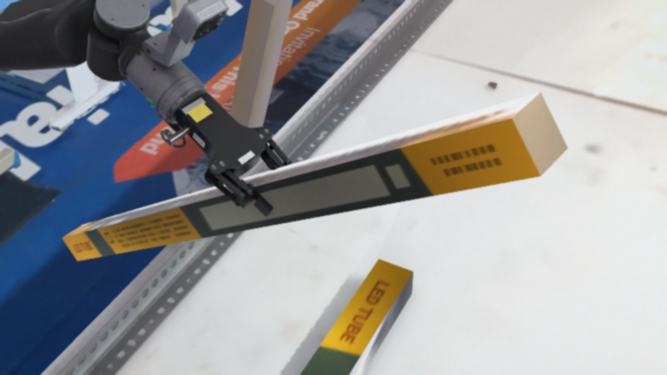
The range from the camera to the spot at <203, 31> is 76.8 cm.
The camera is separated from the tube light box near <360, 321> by 91.6 cm.
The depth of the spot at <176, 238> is 102.4 cm.
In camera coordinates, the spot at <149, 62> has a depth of 84.8 cm.
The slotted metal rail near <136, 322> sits 97.5 cm from the camera.
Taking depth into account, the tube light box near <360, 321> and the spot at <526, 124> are 42.7 cm apart.
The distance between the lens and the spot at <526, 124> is 55.6 cm.
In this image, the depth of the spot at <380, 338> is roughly 93.3 cm.
